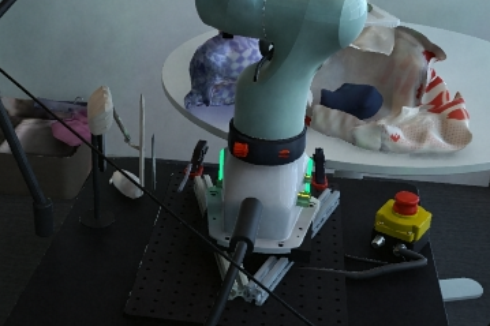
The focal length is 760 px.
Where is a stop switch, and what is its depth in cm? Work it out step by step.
Location: (399, 229)
Endpoints: (394, 256), (411, 192)
Apparent size = √((411 − 394)² + (256 − 192)²) = 66 px
Physical size ≈ 10.6 cm
Distance = focal length × physical size ÷ apparent size = 760 × 10.6 ÷ 66 = 122.1 cm
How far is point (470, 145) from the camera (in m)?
1.567
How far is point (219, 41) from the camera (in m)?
1.563
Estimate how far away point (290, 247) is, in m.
1.131
